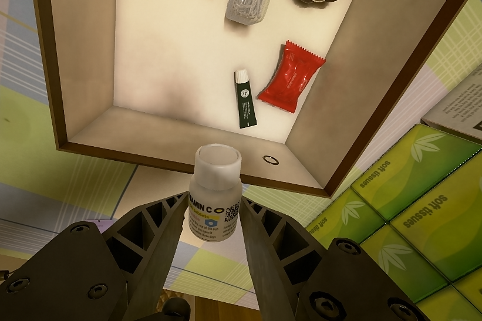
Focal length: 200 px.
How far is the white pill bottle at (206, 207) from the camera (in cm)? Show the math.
Physical size ≈ 2.7 cm
Endpoints: (188, 206), (238, 211)
Apparent size = √((238 - 188)² + (211 - 206)²) = 50 px
Distance from the camera = focal length × physical size / apparent size = 200 × 2.7 / 50 = 10.8 cm
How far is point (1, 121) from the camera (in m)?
0.254
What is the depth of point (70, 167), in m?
0.291
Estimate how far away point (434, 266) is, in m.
0.220
